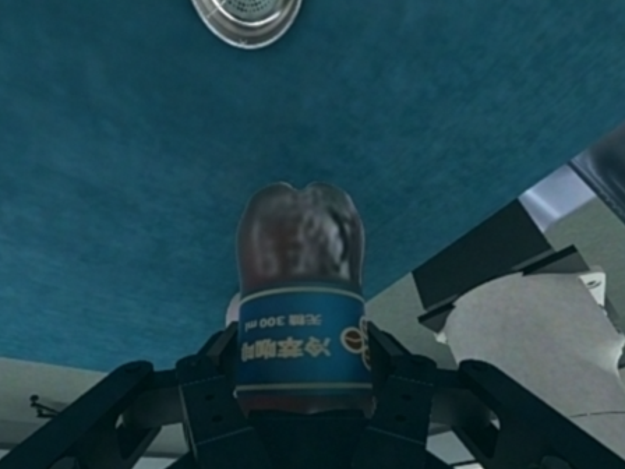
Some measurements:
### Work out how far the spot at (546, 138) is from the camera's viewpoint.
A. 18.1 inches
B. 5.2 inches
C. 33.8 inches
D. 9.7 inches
D

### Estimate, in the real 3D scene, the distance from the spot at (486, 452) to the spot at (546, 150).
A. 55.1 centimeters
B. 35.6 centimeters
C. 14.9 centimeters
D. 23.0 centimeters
D

